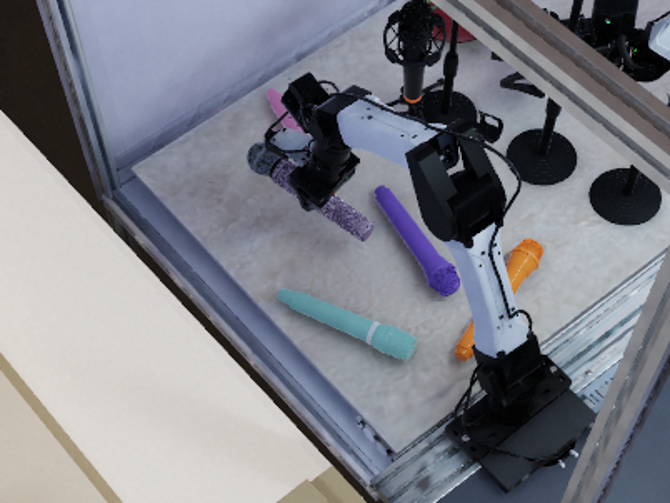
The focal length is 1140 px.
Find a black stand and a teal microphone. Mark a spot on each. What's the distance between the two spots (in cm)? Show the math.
Black stand: at (644, 199), depth ≈ 185.8 cm
Teal microphone: at (390, 338), depth ≈ 172.8 cm
Difference across the image ≈ 48.6 cm
Depth difference = 185.8 - 172.8 = 13.0 cm
Straight-line distance = sqrt(difference across the image^2 + depth difference^2) = sqrt(48.6^2 + 13.0^2) = 50.3 cm
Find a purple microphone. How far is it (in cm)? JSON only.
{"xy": [445, 273], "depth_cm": 177.1}
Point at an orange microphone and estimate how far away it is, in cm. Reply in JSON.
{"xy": [525, 253], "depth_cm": 177.9}
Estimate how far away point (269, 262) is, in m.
1.85
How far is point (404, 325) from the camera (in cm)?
178.7
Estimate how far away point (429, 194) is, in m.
1.42
